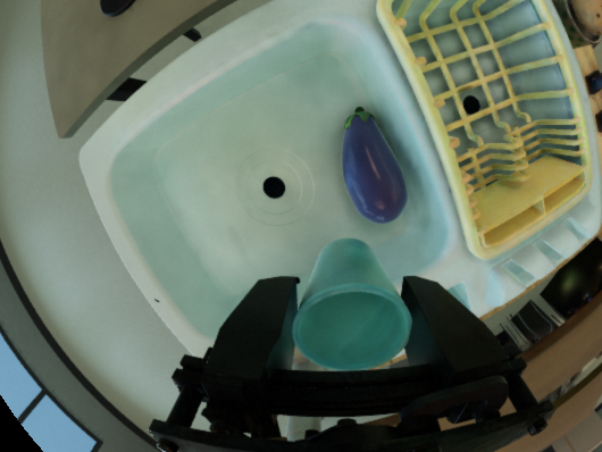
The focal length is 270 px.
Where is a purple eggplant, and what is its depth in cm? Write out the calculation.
Pixel: (370, 192)
Edges: (345, 122), (394, 220)
Apparent size = √((394 - 345)² + (220 - 122)²) = 110 px
Real size ≈ 7.3 cm
Distance from the camera = focal length × real size / apparent size = 270 × 7.3 / 110 = 17.9 cm
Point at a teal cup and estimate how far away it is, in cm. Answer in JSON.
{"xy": [362, 304], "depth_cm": 12.0}
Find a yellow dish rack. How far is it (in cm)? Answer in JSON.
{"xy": [525, 191], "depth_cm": 15.6}
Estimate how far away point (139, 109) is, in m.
0.14
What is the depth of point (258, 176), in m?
0.21
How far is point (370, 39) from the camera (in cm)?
13.3
